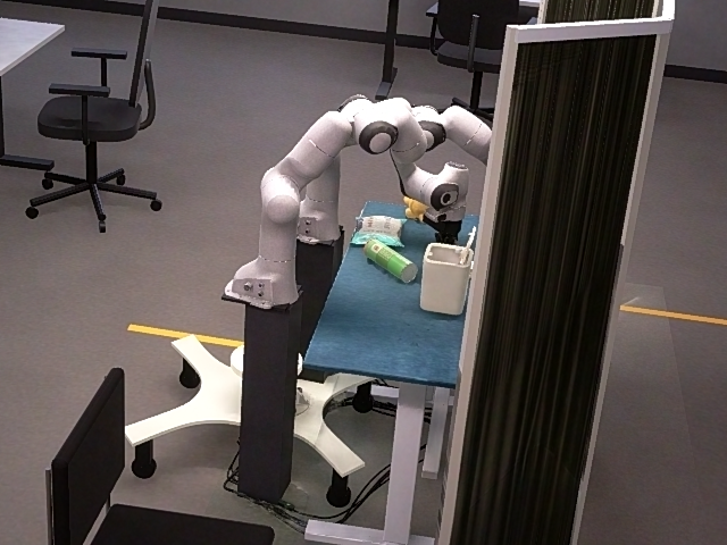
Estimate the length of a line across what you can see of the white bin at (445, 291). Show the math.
Physical size ≈ 14.0 cm
Opposite edges: (423, 264), (470, 272)
Apparent size = √((470 − 423)² + (272 − 264)²) = 48 px
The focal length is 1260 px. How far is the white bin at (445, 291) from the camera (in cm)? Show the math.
Depth = focal length × physical size / apparent size = 1260 × 14.0 / 48 = 367.5 cm
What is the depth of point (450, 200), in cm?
393.1
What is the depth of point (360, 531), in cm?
395.2
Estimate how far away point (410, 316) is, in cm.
380.5
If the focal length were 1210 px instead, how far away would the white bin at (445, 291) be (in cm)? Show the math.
Depth = focal length × physical size / apparent size = 1210 × 14.0 / 48 = 352.9 cm
